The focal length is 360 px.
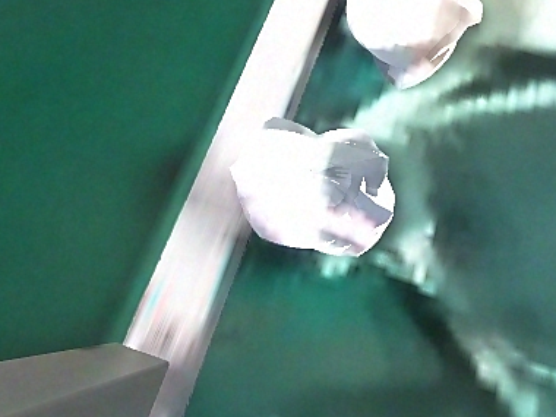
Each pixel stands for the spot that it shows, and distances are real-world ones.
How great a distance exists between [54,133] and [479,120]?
307 millimetres

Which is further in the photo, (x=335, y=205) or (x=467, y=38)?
(x=467, y=38)

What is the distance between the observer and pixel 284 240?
224 mm

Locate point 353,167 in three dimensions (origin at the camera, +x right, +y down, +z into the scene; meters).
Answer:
(0.048, -0.026, 0.218)

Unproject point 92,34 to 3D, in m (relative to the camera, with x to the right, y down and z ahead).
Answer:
(-0.143, -0.139, 0.300)

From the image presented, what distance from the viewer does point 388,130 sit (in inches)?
9.80

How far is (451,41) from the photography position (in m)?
0.24

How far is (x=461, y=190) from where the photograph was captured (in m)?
0.23

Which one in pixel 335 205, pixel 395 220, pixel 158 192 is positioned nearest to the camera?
pixel 335 205

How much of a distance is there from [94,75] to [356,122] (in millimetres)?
201

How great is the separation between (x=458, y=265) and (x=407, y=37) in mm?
168

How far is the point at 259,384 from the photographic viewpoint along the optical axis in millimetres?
220

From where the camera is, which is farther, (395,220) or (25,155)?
(25,155)

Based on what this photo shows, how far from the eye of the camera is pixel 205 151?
0.861 feet

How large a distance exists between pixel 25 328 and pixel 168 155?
0.13 m

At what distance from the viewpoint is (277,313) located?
0.23m

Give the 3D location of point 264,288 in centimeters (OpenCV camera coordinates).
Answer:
(-0.6, 4.9, 23.3)

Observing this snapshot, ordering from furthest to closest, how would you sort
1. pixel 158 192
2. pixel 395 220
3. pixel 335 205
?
pixel 158 192, pixel 395 220, pixel 335 205

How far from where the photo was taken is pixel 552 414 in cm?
19.6

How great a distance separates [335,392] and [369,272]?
7.1 centimetres

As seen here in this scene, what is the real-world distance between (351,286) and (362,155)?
82 millimetres

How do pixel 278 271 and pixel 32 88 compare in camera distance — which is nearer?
pixel 278 271

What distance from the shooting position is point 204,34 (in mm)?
288
